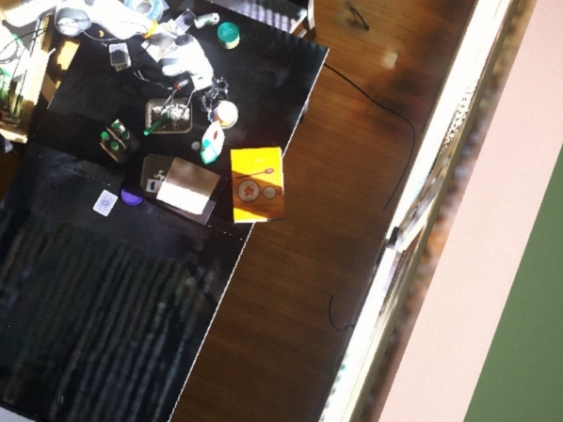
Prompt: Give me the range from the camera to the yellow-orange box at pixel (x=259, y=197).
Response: 11.5 feet

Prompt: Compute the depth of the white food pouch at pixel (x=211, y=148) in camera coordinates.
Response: 11.4 feet

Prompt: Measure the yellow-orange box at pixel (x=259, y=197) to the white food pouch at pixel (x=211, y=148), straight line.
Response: 0.9 feet

